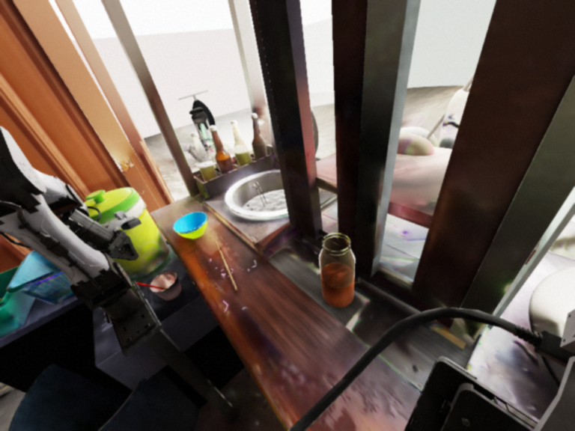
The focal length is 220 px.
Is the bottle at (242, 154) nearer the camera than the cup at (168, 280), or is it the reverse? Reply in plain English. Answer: That's the cup.
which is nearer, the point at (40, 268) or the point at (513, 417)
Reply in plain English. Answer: The closer one is the point at (513, 417).
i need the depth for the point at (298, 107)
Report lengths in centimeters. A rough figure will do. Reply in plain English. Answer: I'd say 44 cm.
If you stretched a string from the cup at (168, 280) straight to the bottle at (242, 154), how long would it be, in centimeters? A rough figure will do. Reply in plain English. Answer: Around 64 cm, point to point.
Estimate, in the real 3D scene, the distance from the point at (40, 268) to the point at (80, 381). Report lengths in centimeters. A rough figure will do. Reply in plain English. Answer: About 51 cm, straight-line.
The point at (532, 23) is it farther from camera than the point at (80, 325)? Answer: No.
